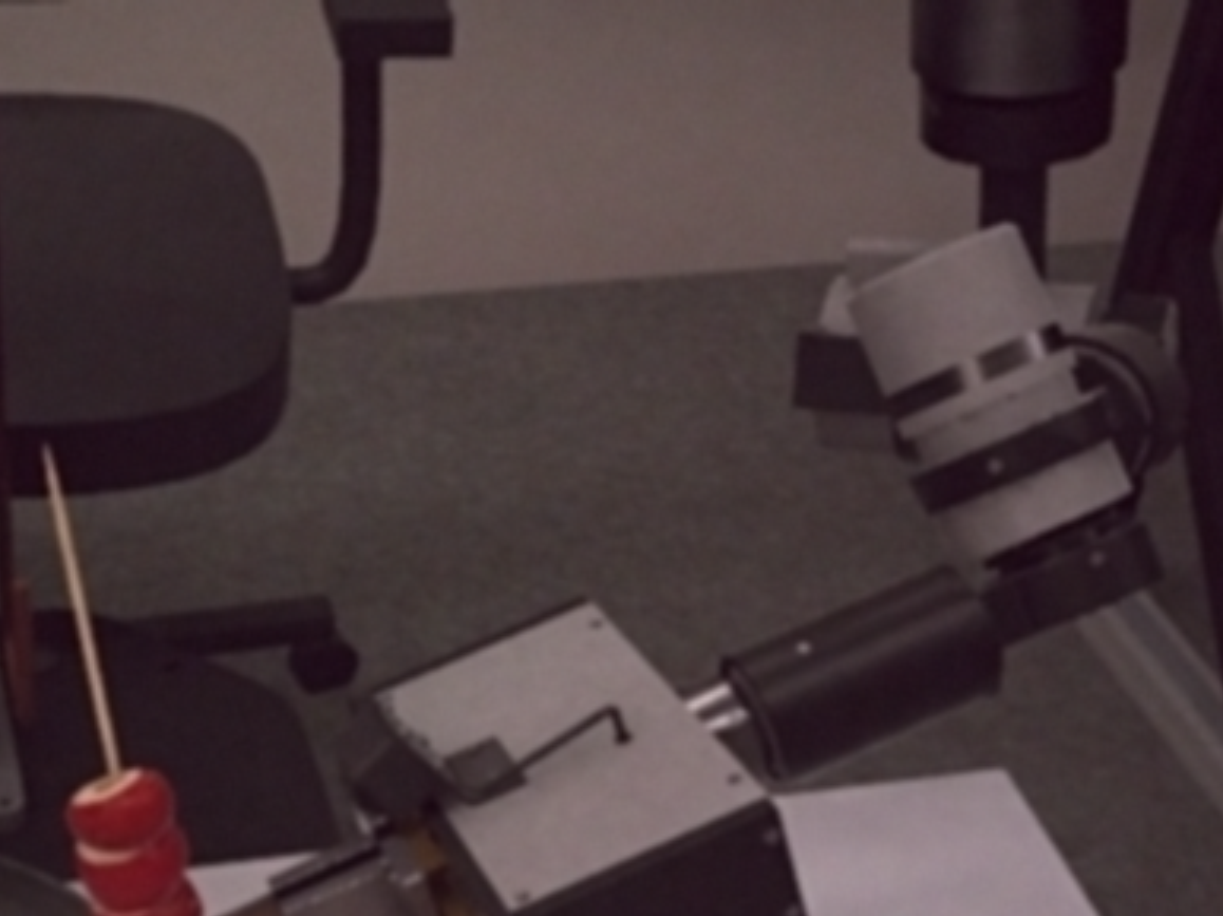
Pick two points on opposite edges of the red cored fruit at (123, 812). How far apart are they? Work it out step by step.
Physical size ≈ 2.9 cm
Opposite edges: (71, 830), (173, 796)
Apparent size = √((173 - 71)² + (830 - 796)²) = 108 px
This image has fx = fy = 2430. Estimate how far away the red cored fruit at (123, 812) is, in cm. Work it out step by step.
Distance = focal length × physical size / apparent size = 2430 × 2.9 / 108 = 65.2 cm
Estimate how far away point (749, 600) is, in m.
2.180
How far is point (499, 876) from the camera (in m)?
0.655
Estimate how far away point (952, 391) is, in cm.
71.3
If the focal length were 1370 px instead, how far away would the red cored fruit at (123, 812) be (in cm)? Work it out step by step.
Distance = focal length × physical size / apparent size = 1370 × 2.9 / 108 = 36.8 cm
